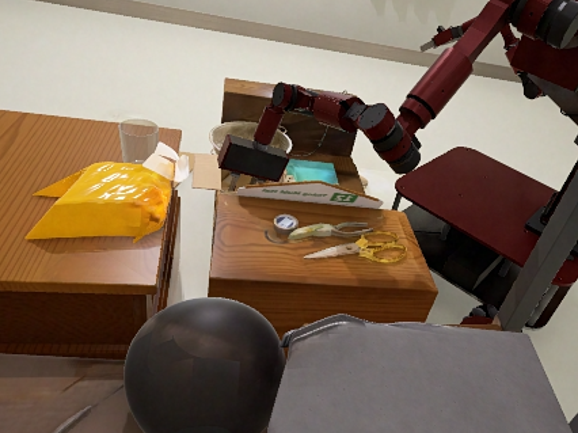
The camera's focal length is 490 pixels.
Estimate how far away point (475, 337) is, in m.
0.851
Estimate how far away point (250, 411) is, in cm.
71.5
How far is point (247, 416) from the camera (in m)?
0.713
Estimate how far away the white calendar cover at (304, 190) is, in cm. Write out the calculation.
True size ≈ 28.5 cm
Opposite edges: (247, 185), (374, 197)
Size in pixels = sqrt((374 - 247)^2 + (197 - 185)^2) = 128 px
Depth = focal length * true size / size in pixels = 490 * 28.5 / 128 = 109.1 cm
